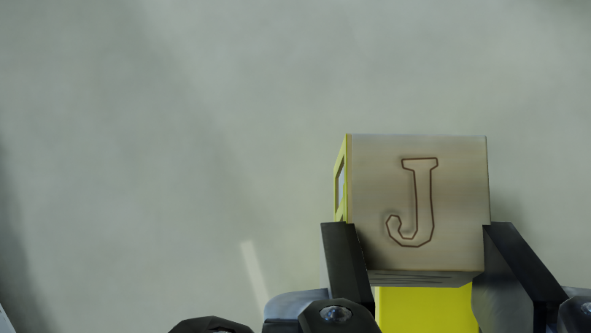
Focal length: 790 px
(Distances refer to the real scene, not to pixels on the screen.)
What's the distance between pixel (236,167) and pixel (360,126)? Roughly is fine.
about 2 inches
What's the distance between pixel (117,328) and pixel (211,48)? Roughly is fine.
about 4 inches
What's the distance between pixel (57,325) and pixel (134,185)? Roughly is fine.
about 2 inches
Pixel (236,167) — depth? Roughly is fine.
about 11 inches
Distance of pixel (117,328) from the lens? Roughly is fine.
about 10 inches
